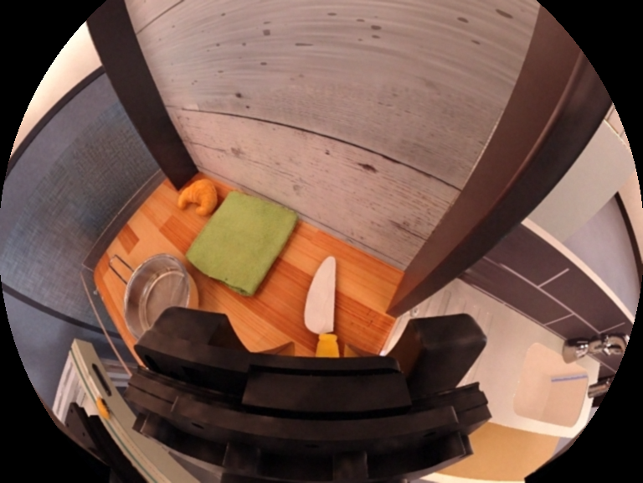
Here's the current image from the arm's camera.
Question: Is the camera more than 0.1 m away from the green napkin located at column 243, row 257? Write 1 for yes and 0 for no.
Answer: 1

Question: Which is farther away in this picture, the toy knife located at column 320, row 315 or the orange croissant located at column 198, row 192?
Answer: The orange croissant.

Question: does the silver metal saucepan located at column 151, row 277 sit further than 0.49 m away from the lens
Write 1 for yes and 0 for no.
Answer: 0

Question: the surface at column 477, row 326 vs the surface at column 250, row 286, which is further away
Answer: The surface at column 250, row 286.

